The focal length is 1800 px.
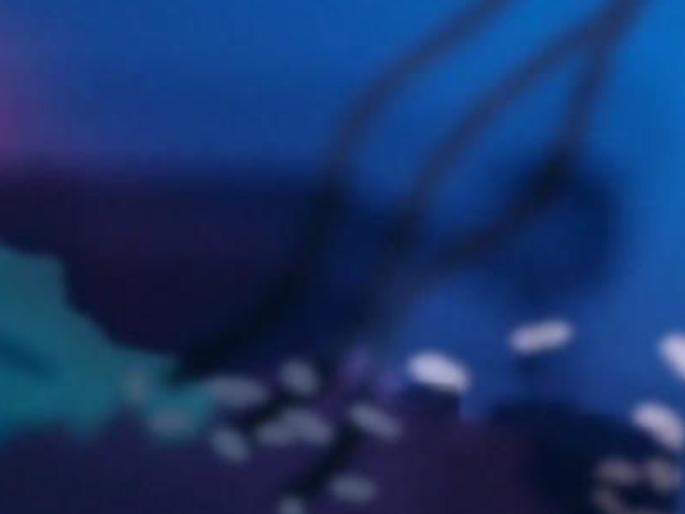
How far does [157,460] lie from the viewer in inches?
11.78

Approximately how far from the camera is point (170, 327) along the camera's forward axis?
11.56 inches

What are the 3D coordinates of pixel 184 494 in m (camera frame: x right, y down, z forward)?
(-0.026, 0.039, 0.301)

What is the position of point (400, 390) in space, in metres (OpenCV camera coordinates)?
(0.009, 0.022, 0.295)

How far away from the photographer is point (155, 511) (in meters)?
0.302

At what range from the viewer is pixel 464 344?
0.292 m

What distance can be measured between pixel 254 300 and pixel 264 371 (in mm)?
12

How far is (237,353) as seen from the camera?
0.294 meters

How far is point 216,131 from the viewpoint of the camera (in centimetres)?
28.5

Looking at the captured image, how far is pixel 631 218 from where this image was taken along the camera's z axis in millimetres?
286

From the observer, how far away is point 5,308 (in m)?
0.294

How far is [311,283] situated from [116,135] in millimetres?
39

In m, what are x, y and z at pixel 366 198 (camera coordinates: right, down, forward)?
(0.004, -0.009, 0.287)

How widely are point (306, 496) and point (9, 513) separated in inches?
1.95

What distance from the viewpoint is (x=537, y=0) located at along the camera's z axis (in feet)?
0.912

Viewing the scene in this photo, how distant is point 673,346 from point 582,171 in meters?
0.033
